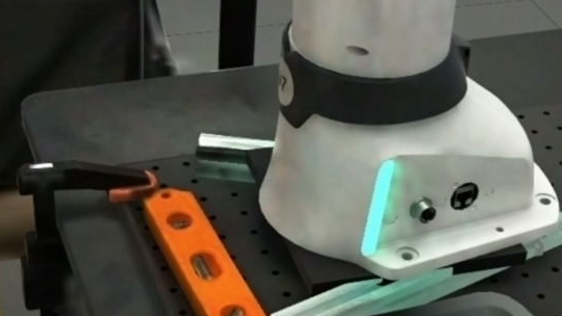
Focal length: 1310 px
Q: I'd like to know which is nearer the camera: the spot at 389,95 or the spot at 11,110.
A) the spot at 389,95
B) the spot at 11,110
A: A)
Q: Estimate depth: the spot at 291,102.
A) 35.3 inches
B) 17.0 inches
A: A)
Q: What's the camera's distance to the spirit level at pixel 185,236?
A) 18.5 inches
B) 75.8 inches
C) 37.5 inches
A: C)
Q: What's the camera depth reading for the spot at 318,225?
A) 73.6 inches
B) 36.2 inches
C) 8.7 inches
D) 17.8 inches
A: B)
